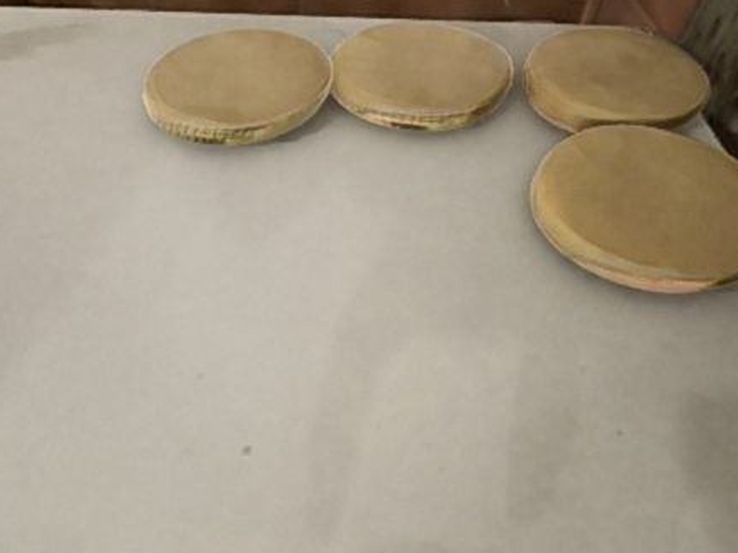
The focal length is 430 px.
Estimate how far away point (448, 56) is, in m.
0.364
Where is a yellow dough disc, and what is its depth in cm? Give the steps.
Pixel: (380, 73)
Endpoints: (332, 76), (511, 76)
Size in the image = 511 − 332 = 179 px
True size ≈ 14.4 cm
Distance = focal length × true size / size in the image = 430 × 14.4 / 179 = 34.6 cm
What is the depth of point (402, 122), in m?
0.326
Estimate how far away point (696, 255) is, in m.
0.245
